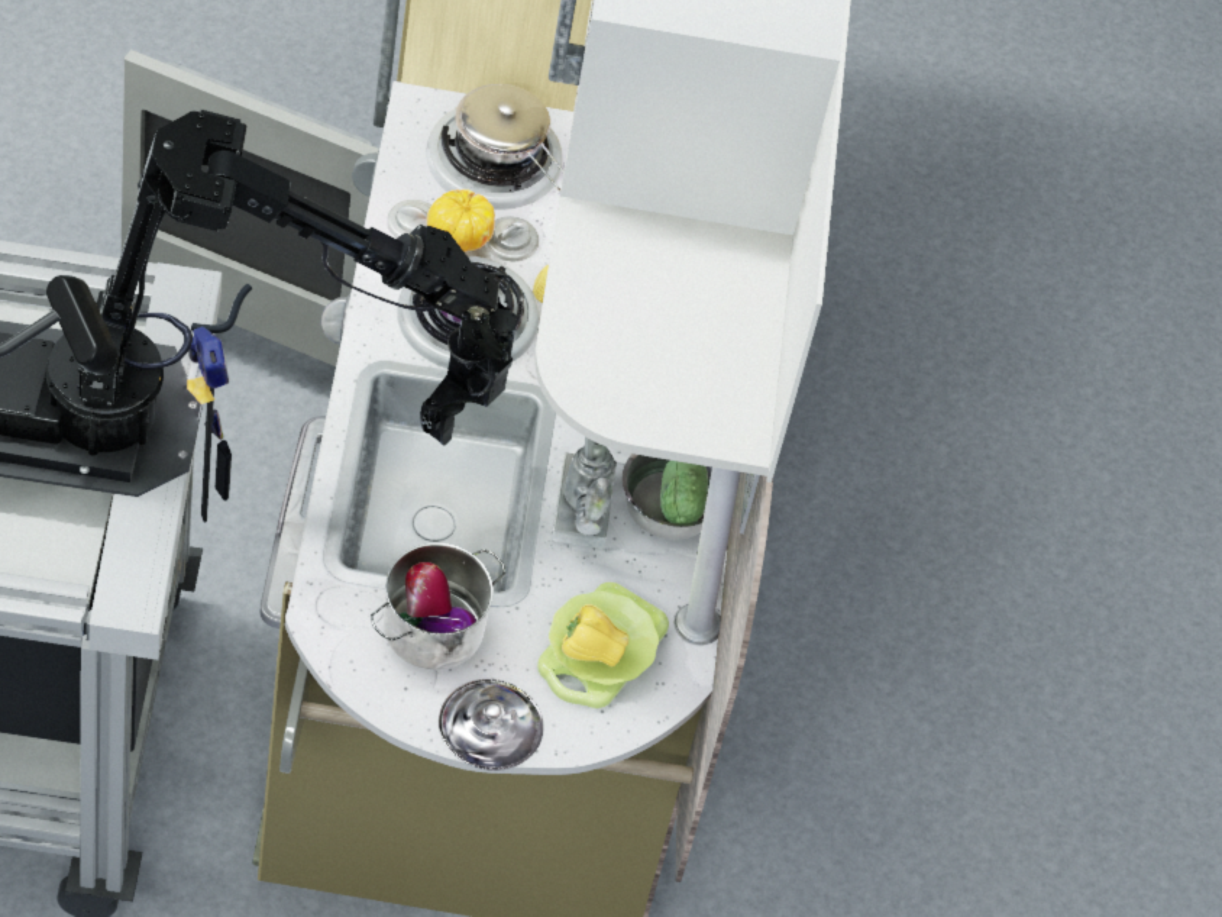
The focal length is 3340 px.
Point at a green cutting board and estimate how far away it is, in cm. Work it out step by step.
Pixel: (594, 690)
Edges: (537, 662), (612, 699)
Apparent span = √((612 − 537)² + (699 − 662)²) = 84 px
True span ≈ 7.4 cm
Distance from the camera = focal length × true span ÷ apparent span = 3340 × 7.4 ÷ 84 = 294.2 cm
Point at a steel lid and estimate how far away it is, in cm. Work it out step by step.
Pixel: (513, 109)
Edges: (460, 118), (549, 118)
Apparent span = 549 − 460 = 89 px
True span ≈ 8.8 cm
Distance from the camera = focal length × true span ÷ apparent span = 3340 × 8.8 ÷ 89 = 330.2 cm
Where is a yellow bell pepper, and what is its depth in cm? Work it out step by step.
Pixel: (598, 635)
Edges: (569, 624), (620, 656)
Apparent span = √((620 − 569)² + (656 − 624)²) = 60 px
True span ≈ 5.3 cm
Distance from the camera = focal length × true span ÷ apparent span = 3340 × 5.3 ÷ 60 = 295.0 cm
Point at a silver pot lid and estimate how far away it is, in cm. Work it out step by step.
Pixel: (511, 733)
Edges: (439, 725), (544, 725)
Apparent span = 544 − 439 = 105 px
True span ≈ 9.2 cm
Distance from the camera = focal length × true span ÷ apparent span = 3340 × 9.2 ÷ 105 = 292.6 cm
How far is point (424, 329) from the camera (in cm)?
313.6
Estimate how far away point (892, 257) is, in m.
3.98
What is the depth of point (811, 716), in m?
3.57
